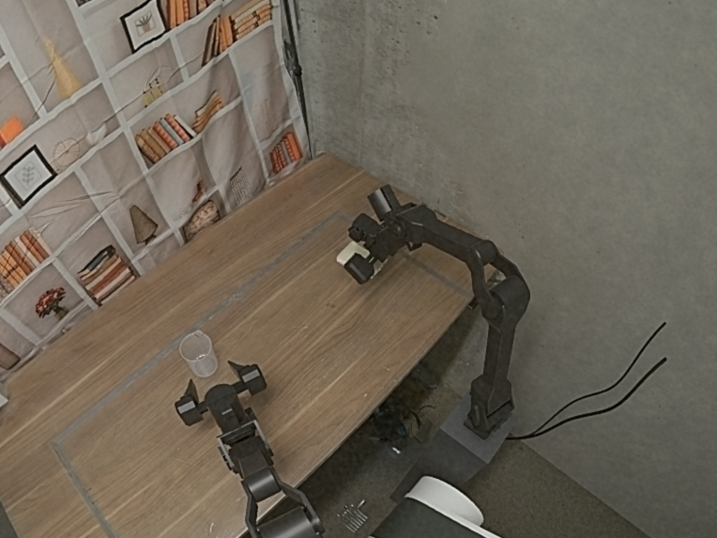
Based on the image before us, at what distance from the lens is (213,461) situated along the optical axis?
0.851 metres

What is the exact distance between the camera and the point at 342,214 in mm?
1355

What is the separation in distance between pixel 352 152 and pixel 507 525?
1.576 metres

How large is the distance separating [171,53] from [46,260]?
589mm

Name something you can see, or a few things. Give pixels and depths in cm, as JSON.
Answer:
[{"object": "clear measuring cup", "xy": [200, 346], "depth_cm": 99.0}]

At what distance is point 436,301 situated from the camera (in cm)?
115.9

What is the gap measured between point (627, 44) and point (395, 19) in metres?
0.599

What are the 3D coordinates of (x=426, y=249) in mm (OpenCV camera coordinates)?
(199, -57, 1278)

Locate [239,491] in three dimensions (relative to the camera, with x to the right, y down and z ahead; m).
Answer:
(-0.235, 0.466, 0.815)

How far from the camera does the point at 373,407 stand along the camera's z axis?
96.1 centimetres

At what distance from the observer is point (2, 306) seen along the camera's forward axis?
798 mm

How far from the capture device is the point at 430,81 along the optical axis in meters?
1.111

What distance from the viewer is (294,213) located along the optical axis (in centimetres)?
134.9

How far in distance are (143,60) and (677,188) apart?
4.095ft

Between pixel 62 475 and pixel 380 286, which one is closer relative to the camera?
pixel 62 475

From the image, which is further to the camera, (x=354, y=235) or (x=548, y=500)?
(x=548, y=500)

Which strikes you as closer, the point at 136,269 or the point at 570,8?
the point at 570,8

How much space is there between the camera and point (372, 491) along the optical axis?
1.619m
